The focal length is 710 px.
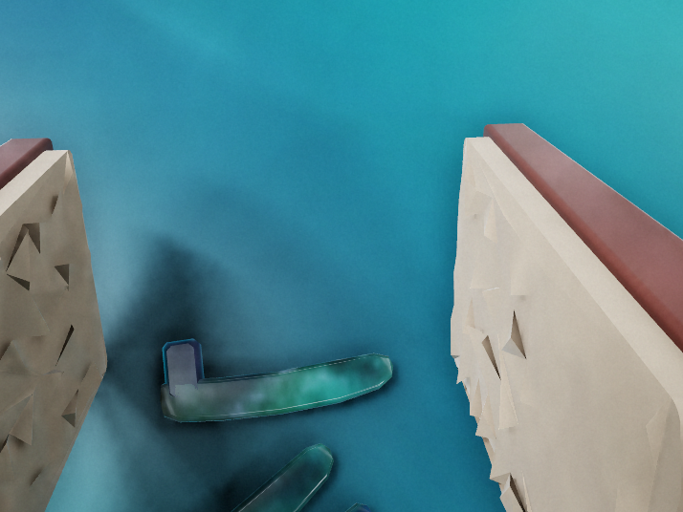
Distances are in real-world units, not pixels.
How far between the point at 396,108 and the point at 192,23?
0.027 meters

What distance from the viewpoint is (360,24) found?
87 millimetres

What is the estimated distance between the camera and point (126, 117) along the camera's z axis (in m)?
0.083

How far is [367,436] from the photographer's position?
7.4 centimetres

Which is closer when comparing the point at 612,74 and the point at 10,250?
the point at 10,250

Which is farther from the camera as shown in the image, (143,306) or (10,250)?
(143,306)

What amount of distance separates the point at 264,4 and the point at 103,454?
0.055m

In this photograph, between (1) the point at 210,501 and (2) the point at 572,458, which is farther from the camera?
(1) the point at 210,501

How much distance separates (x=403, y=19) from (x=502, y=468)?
5.7 centimetres

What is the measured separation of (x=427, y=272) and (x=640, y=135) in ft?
0.101

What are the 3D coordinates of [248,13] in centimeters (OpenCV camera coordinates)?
(-1.1, -3.0, 8.7)

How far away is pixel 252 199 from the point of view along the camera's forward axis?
0.081 meters

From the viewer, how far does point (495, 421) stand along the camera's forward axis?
54 millimetres

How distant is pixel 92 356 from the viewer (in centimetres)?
6.4

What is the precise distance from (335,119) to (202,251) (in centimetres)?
2.2

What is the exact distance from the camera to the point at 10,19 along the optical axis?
0.280 ft

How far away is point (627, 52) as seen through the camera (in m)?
0.087

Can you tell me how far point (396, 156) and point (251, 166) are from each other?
0.017 metres

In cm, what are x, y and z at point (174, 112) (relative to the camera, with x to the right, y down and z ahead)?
(-2.0, -1.7, 8.3)

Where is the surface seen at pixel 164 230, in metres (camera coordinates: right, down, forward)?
(-0.020, -0.003, 0.079)

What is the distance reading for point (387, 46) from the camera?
86 millimetres
